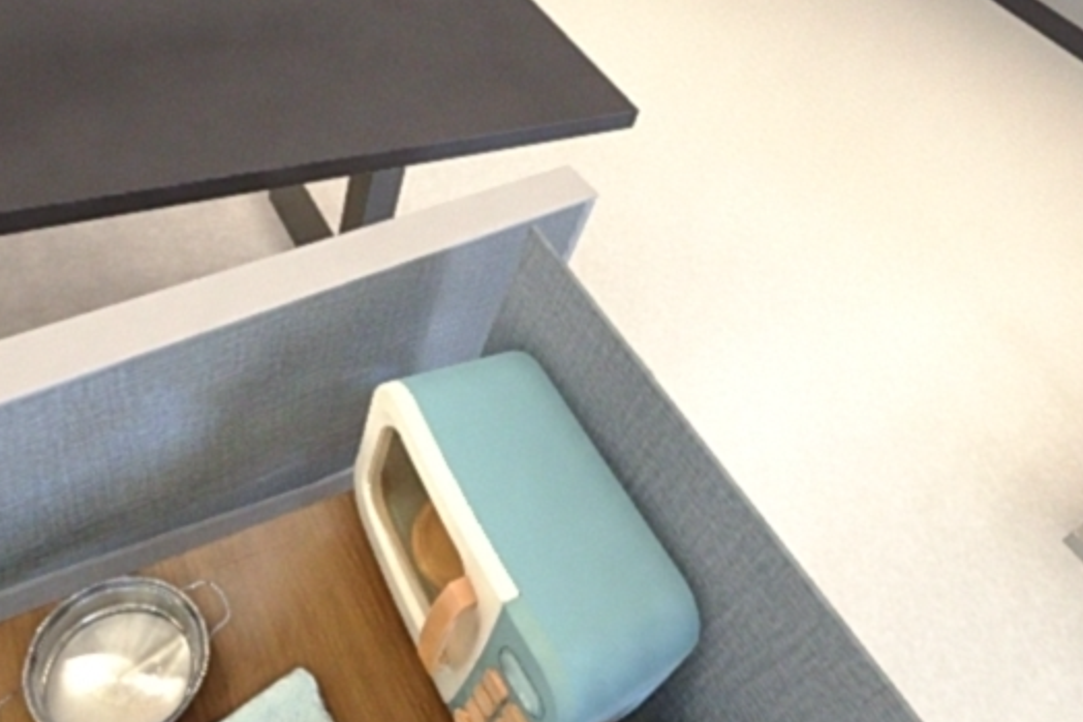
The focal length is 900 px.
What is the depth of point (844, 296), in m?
2.123
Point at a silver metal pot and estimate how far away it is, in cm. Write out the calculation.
Pixel: (127, 698)
Edges: (39, 628), (184, 709)
Size in the image = √((184 − 39)² + (709 − 628)²) = 166 px
True size ≈ 9.8 cm
Depth = focal length × true size ÷ size in the image = 900 × 9.8 ÷ 166 = 53.1 cm
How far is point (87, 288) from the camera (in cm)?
157.0
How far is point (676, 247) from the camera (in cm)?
209.0
